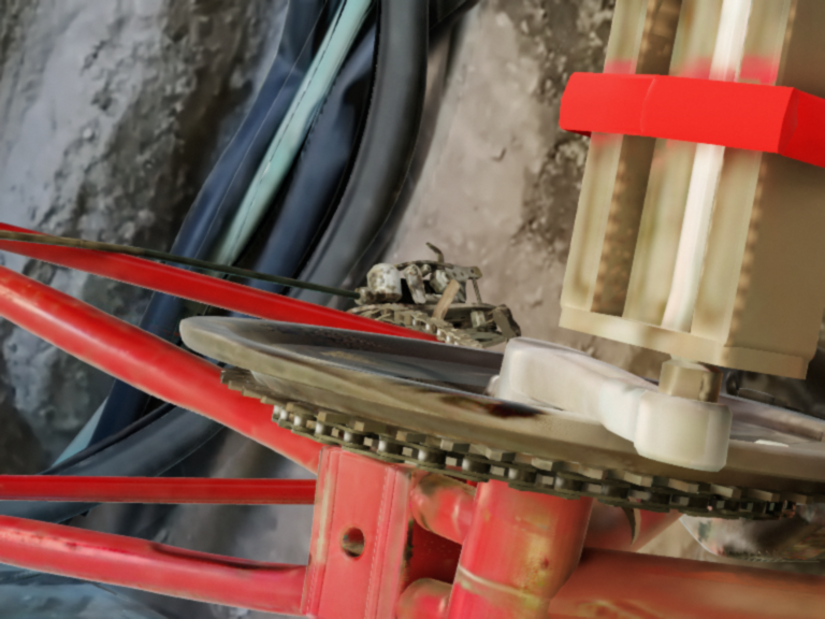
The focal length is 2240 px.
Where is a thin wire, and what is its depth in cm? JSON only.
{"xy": [154, 254], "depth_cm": 102.6}
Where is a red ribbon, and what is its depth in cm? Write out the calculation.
Location: (740, 104)
Edges: (691, 141), (699, 78)
Apparent span = sqrt((699 - 691)^2 + (141 - 78)^2) = 64 px
Physical span: about 1.4 cm
Depth = focal length * physical span / apparent span = 2240 * 1.4 / 64 = 49.0 cm
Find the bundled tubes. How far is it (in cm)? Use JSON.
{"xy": [223, 222], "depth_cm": 164.2}
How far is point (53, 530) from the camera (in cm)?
81.5
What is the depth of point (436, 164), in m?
1.612
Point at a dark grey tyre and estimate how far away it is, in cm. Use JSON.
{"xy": [374, 171], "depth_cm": 158.1}
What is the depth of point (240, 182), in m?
1.641
